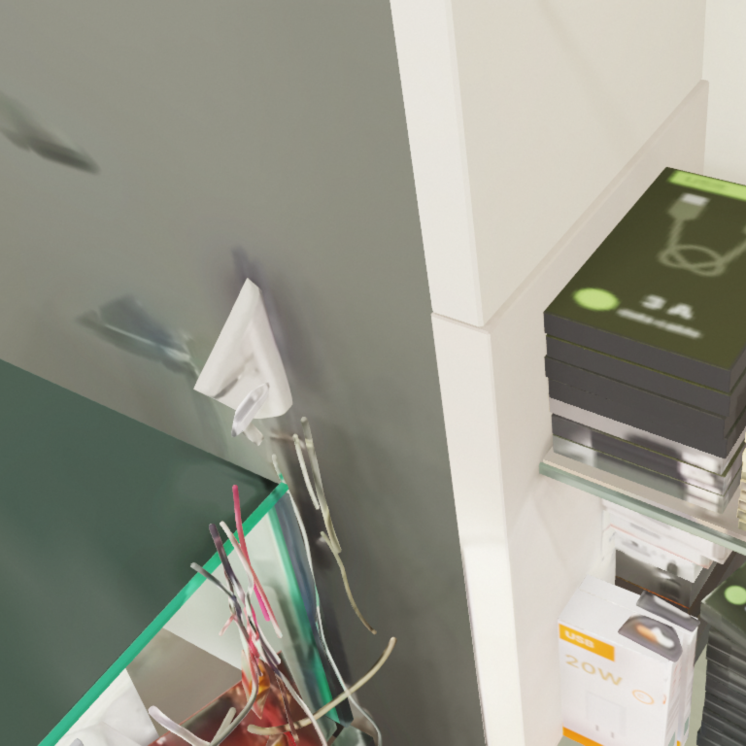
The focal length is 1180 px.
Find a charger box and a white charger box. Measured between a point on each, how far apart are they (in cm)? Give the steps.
Charger box: pixel (673, 618), depth ~ 83.7 cm
White charger box: pixel (611, 677), depth ~ 86.1 cm
Difference in the image plane ~ 6.3 cm
Depth difference = 86.1 - 83.7 = 2.4 cm
Straight-line distance = sqrt(difference in the image plane**2 + depth difference**2) = sqrt(6.3**2 + 2.4**2) = 6.7 cm
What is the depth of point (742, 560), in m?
1.015
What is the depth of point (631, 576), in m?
0.929
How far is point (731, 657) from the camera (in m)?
0.837
